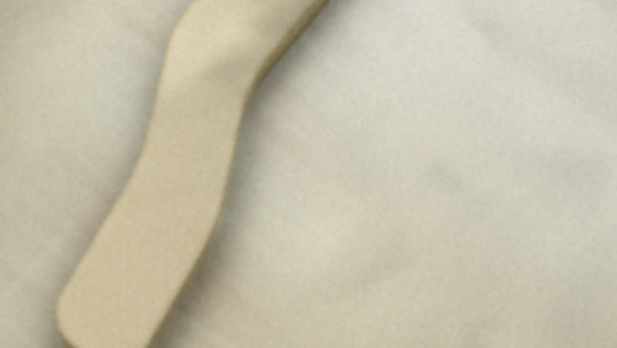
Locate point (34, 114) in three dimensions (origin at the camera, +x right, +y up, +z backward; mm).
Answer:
(-107, 23, -688)

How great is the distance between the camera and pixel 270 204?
680mm

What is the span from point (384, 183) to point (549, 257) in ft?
0.23

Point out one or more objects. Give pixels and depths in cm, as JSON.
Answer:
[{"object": "wooden stick", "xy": [119, 338], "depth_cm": 63.7}]

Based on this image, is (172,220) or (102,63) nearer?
(172,220)

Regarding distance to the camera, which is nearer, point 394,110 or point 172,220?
point 172,220

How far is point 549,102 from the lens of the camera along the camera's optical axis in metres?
0.71

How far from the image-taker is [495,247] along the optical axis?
68.0 cm

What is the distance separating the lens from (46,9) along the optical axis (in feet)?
2.32

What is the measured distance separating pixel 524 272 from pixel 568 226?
0.086ft

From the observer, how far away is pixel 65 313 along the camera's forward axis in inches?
25.15

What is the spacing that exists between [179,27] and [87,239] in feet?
0.30

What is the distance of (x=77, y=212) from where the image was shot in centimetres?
67.3

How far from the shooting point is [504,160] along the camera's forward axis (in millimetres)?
696

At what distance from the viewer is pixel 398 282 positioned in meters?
0.67

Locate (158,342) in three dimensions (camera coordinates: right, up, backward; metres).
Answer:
(-0.055, -0.062, -0.654)

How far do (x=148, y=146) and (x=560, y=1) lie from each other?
183 millimetres
